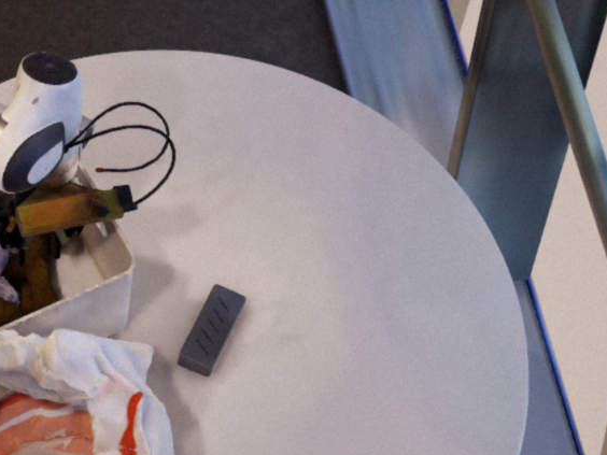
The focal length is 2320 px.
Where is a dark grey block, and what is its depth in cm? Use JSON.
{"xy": [220, 322], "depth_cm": 317.7}
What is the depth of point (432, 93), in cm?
431.1
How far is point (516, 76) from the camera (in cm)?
354.4
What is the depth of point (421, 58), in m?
4.349
